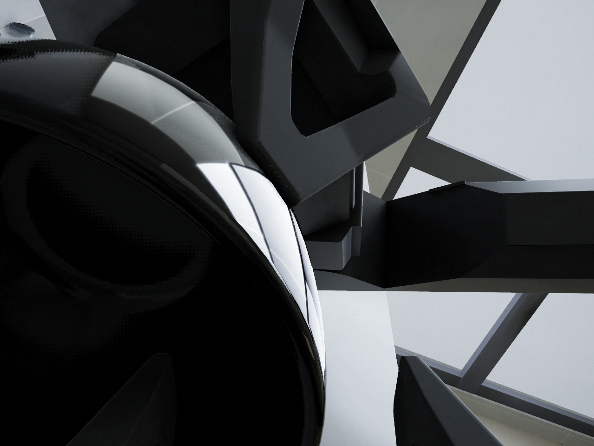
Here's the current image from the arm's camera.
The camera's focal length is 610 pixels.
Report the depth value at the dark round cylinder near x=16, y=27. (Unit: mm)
roughly 915 mm
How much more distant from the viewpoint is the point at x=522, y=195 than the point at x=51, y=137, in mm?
roughly 412 mm
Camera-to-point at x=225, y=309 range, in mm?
roughly 149 mm
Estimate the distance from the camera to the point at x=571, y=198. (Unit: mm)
roughly 473 mm
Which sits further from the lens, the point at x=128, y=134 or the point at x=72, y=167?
the point at x=72, y=167
